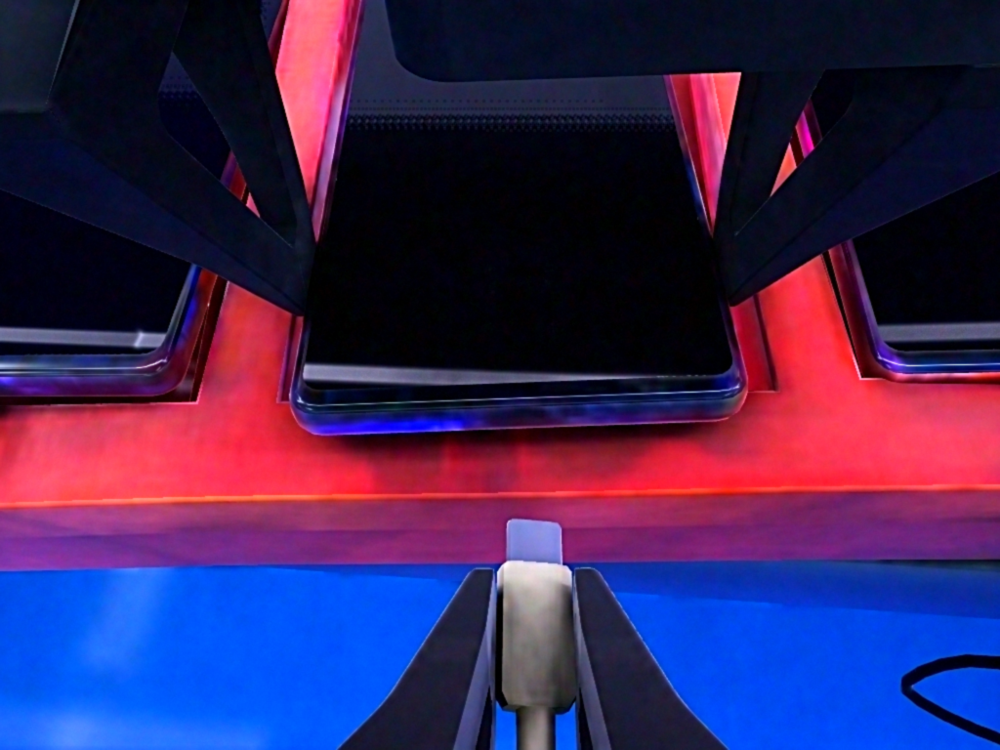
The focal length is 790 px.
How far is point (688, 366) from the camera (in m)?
0.131
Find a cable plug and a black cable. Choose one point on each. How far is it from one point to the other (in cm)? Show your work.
Cable plug: pixel (540, 627), depth ≈ 10.5 cm
Black cable: pixel (949, 719), depth ≈ 31.1 cm
Difference in the image plane ≈ 20.1 cm
Depth difference = 31.1 − 10.5 = 20.6 cm
Total distance = √(difference in the image plane² + depth difference²) = √(20.1² + 20.6²) = 28.8 cm
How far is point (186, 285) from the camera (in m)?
0.154
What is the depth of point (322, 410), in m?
0.129
